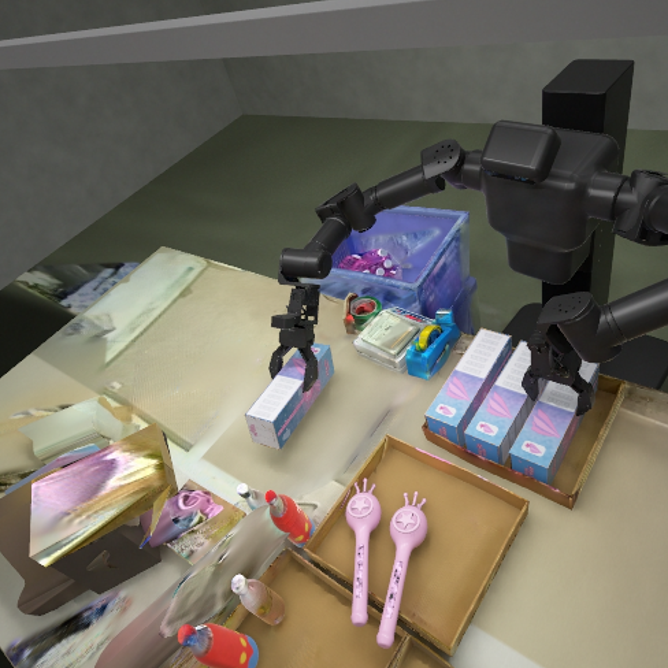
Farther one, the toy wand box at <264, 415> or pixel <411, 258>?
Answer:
pixel <411, 258>
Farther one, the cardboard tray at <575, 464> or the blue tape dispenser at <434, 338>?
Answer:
the blue tape dispenser
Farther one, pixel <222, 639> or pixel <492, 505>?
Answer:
pixel <492, 505>
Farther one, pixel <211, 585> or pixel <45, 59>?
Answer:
pixel <211, 585>
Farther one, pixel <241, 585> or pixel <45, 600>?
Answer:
pixel <45, 600>
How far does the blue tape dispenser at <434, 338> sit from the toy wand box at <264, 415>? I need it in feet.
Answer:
1.7 feet
